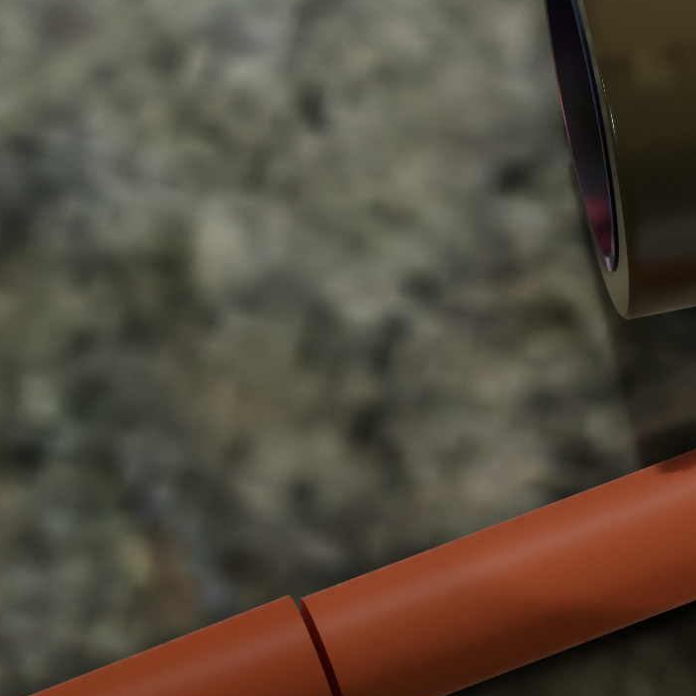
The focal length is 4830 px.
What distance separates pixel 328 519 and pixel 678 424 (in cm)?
4.5

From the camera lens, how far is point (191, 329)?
0.604 meters

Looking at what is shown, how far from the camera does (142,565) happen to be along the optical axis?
59.2 cm

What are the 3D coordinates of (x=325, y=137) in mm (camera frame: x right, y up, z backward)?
(-3, 27, -613)

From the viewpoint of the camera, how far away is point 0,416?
600 millimetres

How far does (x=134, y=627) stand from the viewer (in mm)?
589

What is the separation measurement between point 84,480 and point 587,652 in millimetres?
66

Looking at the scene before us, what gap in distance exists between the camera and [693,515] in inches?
22.54

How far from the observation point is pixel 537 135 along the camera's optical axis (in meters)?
0.612

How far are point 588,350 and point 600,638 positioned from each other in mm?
38

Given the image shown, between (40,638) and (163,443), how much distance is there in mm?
29

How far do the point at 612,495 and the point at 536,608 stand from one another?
1.7cm

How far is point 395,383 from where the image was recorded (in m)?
0.600

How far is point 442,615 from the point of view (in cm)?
56.9

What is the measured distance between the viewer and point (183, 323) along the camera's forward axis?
0.604m

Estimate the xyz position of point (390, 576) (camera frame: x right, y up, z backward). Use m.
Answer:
(0.005, -0.027, -0.573)

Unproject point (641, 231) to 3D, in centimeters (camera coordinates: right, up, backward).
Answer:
(3.4, 1.4, -56.3)
